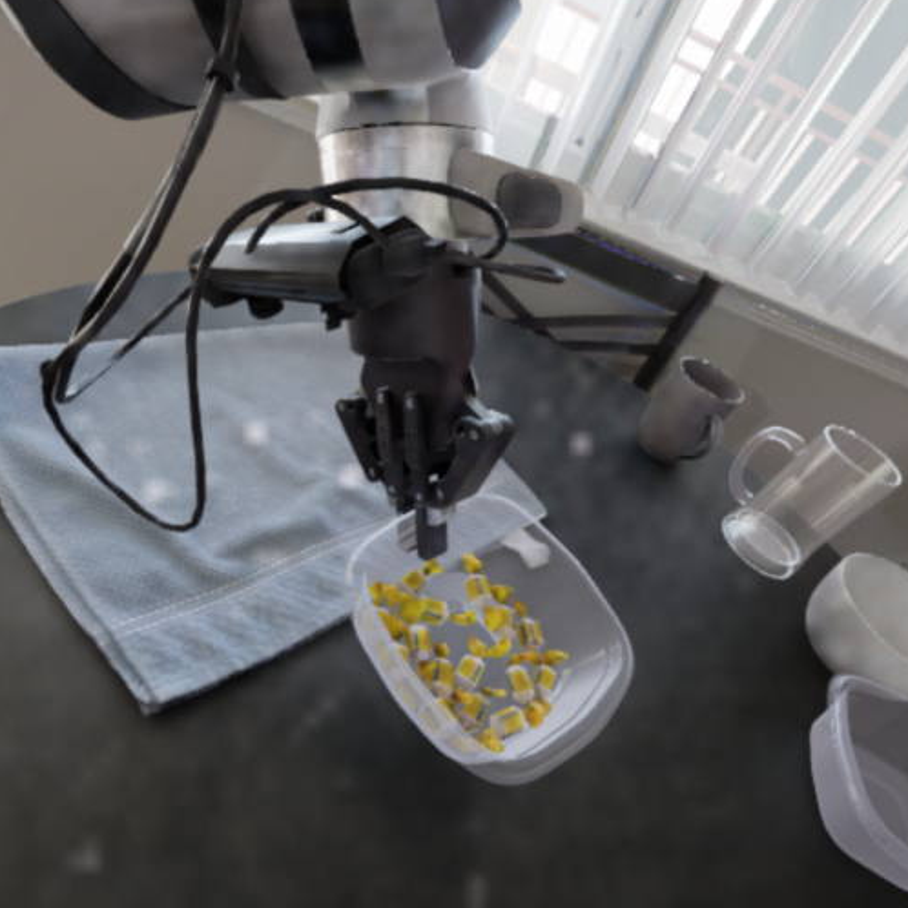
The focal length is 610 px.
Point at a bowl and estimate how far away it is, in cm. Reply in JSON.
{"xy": [859, 622], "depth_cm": 56.3}
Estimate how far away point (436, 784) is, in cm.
39.6
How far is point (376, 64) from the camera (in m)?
0.209
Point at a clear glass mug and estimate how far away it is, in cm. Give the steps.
Pixel: (839, 476)
Edges: (754, 436), (836, 533)
Size in pixels = √((836 − 754)² + (533 − 436)²) = 127 px
Actual size ≈ 13.5 cm
Depth = focal length × actual size ÷ size in pixels = 610 × 13.5 ÷ 127 = 64.8 cm
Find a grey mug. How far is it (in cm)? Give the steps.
Pixel: (695, 420)
Edges: (660, 459), (719, 370)
Size in pixels = √((719 − 660)² + (459 − 370)²) = 107 px
Actual size ≈ 13.1 cm
Depth = focal length × actual size ÷ size in pixels = 610 × 13.1 ÷ 107 = 74.7 cm
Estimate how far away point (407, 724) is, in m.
0.416
